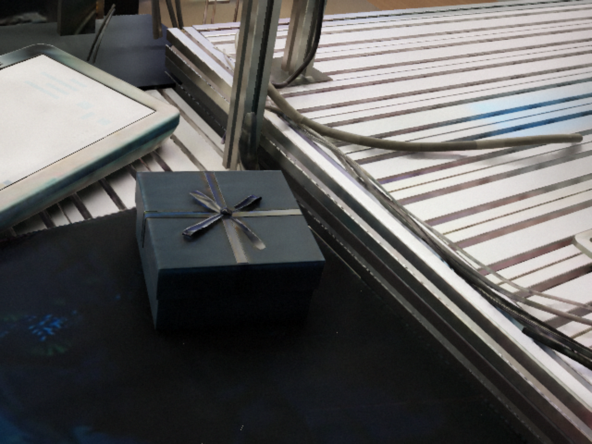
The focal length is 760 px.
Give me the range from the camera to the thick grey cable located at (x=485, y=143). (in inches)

35.1

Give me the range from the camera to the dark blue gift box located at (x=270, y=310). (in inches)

27.6

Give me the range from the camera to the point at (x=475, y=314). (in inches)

26.5

